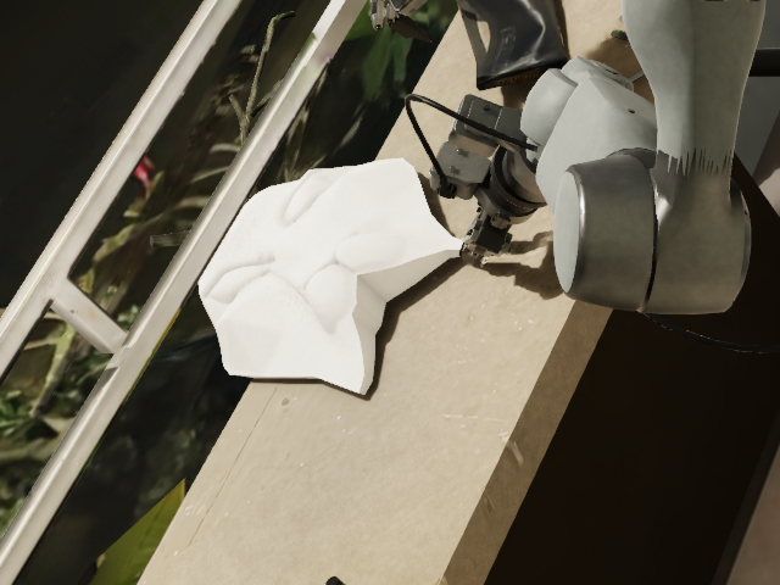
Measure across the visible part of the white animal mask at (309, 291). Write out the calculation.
True size ≈ 28.1 cm
Edges: (250, 377), (402, 158)
Size in the image = √((402 − 250)² + (377 − 158)²) = 267 px
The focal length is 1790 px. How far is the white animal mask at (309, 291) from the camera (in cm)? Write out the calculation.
Depth = focal length × true size / size in the image = 1790 × 28.1 / 267 = 188.4 cm
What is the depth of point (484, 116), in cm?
153.2
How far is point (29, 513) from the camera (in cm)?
170.2
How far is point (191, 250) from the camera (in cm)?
184.3
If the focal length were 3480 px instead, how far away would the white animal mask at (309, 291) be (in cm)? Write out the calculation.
Depth = focal length × true size / size in the image = 3480 × 28.1 / 267 = 366.2 cm
